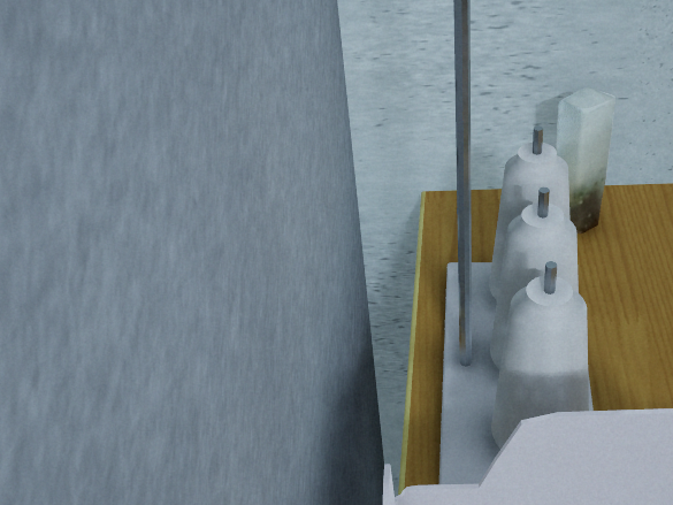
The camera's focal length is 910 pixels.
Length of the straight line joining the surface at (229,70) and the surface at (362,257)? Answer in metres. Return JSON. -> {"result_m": 0.422}
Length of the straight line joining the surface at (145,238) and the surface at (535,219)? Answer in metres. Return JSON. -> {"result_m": 0.267}
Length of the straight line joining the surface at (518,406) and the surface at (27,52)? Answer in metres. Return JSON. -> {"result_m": 0.333}
